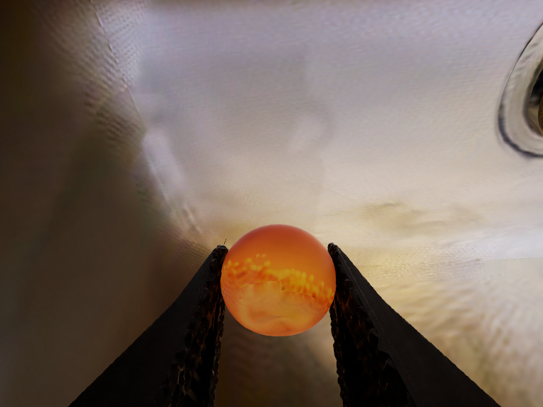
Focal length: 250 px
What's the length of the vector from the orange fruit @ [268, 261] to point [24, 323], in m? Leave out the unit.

0.079

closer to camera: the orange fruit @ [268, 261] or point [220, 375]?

orange fruit @ [268, 261]

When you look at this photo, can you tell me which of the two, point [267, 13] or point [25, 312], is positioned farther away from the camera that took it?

point [267, 13]

